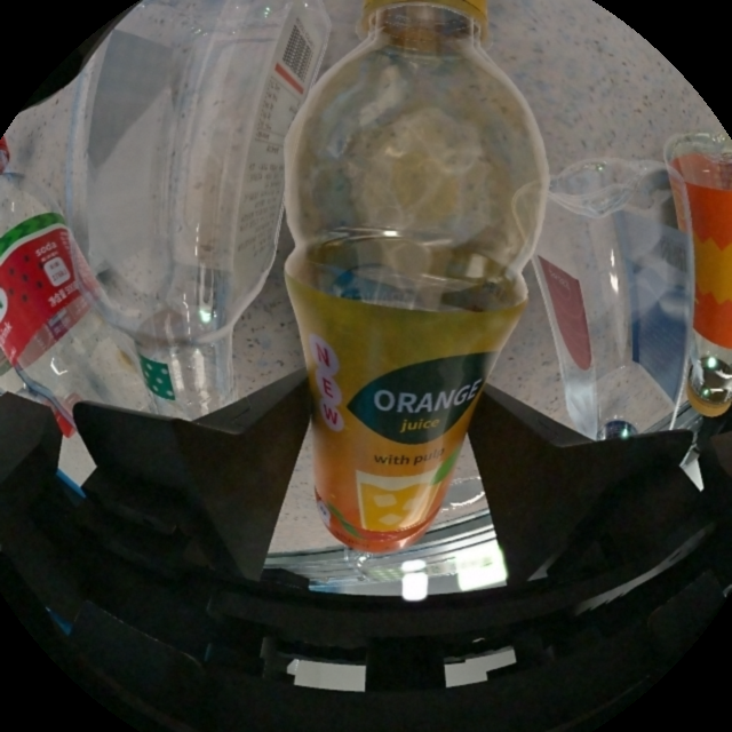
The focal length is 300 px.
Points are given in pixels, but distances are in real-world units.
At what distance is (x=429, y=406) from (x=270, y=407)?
0.04 metres

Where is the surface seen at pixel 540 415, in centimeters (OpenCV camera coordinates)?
(4.8, 1.4, 7.1)

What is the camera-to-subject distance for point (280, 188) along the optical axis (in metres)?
0.08

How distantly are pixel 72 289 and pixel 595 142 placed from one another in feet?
0.72

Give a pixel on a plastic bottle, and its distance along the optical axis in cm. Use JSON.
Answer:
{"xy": [407, 222], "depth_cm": 4.0}

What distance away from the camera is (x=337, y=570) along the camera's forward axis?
33.9cm

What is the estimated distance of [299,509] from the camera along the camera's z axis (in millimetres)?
218

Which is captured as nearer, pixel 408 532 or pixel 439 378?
pixel 439 378

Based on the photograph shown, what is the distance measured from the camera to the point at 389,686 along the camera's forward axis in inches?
0.88

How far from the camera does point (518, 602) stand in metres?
0.02

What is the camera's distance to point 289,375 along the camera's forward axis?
0.308ft

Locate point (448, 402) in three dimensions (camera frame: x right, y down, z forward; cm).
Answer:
(1.9, 0.8, 6.6)

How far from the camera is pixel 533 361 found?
5.00 inches

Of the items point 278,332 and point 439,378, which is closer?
point 439,378

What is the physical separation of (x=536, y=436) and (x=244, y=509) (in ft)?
0.23

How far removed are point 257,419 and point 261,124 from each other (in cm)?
6.6

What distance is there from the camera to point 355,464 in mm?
83

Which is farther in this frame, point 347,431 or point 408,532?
point 408,532
